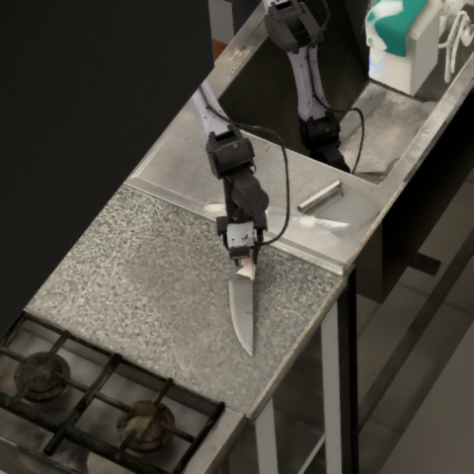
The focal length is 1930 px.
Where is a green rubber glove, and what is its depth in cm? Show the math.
Pixel: (381, 30)
Edges: (368, 11), (409, 27)
Size in the image = √((409 - 368)² + (27 - 11)²) = 44 px
Physical size ≈ 8.8 cm
Distance = focal length × physical size / size in the image = 1930 × 8.8 / 44 = 386.0 cm
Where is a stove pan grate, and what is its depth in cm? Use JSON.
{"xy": [119, 457], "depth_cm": 370.9}
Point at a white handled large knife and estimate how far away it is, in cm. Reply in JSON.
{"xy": [243, 325], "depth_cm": 388.3}
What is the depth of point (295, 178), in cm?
412.0
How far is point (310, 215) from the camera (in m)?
4.048
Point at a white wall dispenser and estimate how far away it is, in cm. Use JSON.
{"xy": [398, 73], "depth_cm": 382.9}
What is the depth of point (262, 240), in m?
3.896
